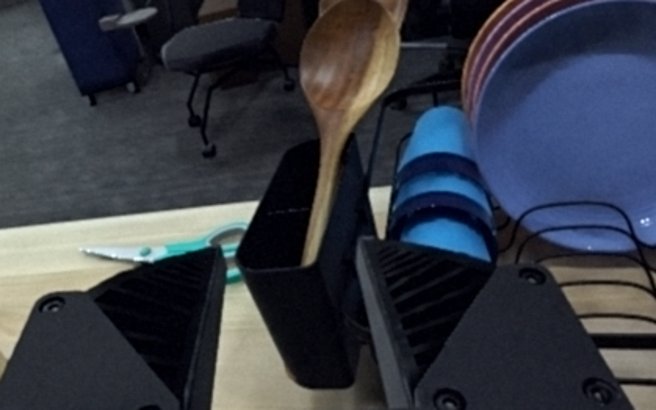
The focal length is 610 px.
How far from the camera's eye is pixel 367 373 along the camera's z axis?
16.83 inches

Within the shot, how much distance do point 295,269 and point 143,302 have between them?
15.6 centimetres

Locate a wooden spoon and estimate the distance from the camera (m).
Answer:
(354, 47), 0.393 m

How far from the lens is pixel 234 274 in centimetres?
52.4

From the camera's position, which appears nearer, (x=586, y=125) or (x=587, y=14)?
(x=587, y=14)

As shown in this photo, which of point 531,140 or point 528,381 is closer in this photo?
point 528,381

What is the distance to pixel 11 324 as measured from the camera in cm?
54.4

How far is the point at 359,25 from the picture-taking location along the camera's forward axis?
1.283ft

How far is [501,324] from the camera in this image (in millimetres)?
144

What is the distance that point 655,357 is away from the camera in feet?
1.305

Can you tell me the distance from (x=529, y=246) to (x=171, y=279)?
37.7 cm

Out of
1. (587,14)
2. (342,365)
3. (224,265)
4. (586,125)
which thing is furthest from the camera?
(586,125)

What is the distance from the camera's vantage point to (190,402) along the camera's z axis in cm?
13.3

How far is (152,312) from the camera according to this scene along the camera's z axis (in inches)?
6.63

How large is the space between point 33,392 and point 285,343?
0.233 metres

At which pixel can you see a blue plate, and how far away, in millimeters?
(619,111), 439 millimeters

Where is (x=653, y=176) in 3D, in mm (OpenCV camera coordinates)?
(226, -21, 448)

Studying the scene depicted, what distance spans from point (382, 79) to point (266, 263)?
0.134 metres

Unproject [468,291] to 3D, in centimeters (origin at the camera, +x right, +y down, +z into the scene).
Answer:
(3.6, 2.2, 16.3)
